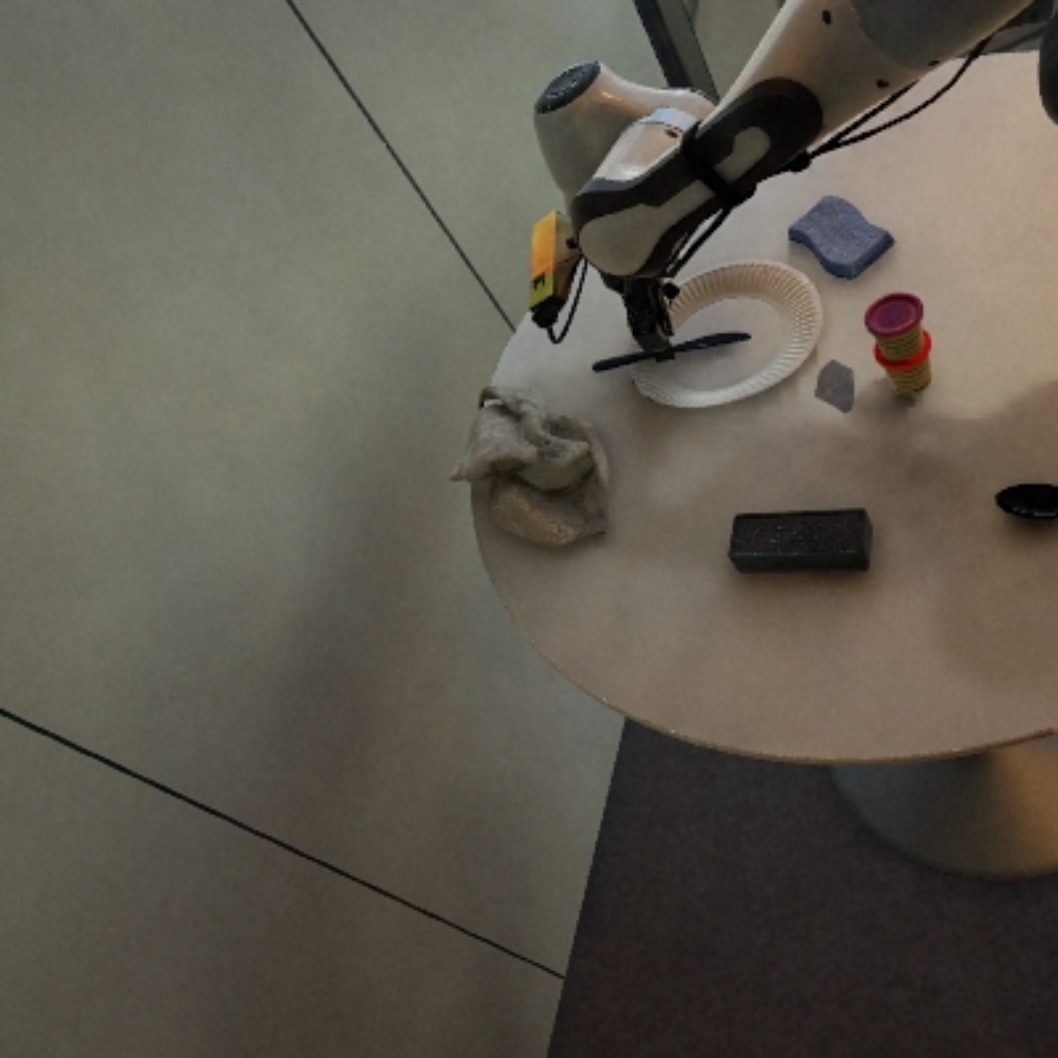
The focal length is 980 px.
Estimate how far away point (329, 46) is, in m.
1.394
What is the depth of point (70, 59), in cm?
105.5
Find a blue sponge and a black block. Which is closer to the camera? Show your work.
Blue sponge: at (842, 257), depth ~ 108.9 cm
Black block: at (845, 543), depth ~ 89.5 cm
Depths: 89.5 < 108.9
Closer: black block
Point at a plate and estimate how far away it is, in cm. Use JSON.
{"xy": [776, 324], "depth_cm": 111.3}
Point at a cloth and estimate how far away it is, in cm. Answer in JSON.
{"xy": [543, 490], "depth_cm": 113.7}
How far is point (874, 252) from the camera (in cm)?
107.9
